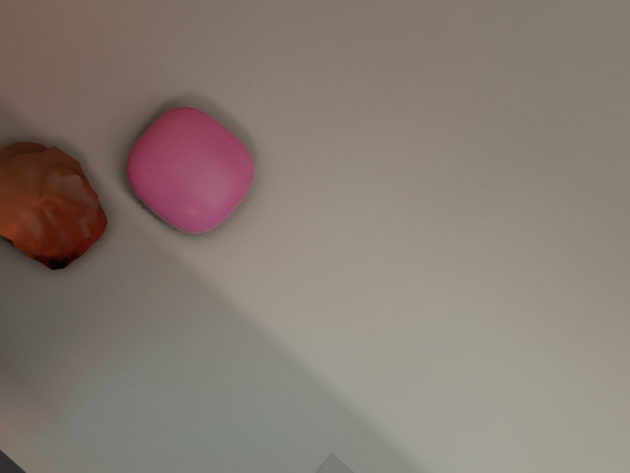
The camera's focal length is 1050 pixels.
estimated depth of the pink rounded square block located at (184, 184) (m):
0.685
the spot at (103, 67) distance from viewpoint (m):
0.725
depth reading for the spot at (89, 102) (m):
0.722
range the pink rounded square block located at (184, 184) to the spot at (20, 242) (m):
0.117
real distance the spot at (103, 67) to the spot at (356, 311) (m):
0.244
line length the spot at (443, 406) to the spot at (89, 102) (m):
0.322
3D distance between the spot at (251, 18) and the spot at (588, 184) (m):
0.267
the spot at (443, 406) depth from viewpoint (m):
0.719
